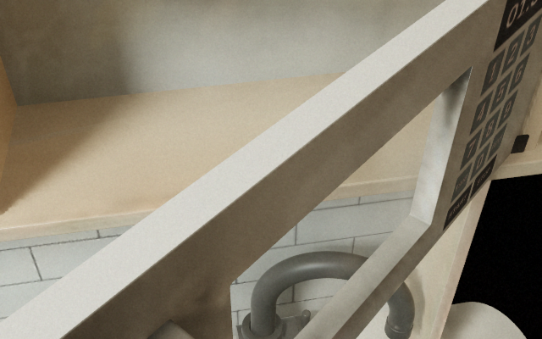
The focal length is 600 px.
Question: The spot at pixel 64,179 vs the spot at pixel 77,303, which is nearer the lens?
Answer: the spot at pixel 77,303

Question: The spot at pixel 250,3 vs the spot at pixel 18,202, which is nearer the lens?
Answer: the spot at pixel 18,202

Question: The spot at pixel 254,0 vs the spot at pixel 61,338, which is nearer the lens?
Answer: the spot at pixel 61,338

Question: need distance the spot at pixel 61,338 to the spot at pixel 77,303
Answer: around 0.7 cm

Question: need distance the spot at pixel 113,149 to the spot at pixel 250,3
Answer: around 11.4 cm

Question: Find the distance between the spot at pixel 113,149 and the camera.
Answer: around 32.7 cm

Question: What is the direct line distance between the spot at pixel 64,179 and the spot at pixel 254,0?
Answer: around 14.5 cm

